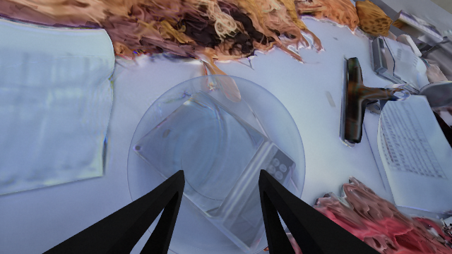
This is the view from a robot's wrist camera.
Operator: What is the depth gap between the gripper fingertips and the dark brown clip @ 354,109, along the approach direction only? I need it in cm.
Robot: 24.5 centimetres in the pointing direction.
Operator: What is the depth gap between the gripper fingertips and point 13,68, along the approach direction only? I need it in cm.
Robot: 17.3 centimetres in the pointing direction.
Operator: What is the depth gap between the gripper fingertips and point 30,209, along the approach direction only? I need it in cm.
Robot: 3.2 centimetres in the pointing direction.
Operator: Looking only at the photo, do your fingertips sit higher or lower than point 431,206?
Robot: In the photo, the fingertips appear higher than point 431,206.
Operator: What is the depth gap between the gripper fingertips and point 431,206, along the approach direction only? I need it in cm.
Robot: 10.8 centimetres in the pointing direction.
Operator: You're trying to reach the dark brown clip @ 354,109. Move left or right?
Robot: Right, no doubt.
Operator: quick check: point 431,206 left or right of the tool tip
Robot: Right, no doubt.
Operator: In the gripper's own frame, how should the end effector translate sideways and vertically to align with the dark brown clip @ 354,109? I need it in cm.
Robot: It's 29.7 centimetres right and 2.6 centimetres down in the gripper's frame.
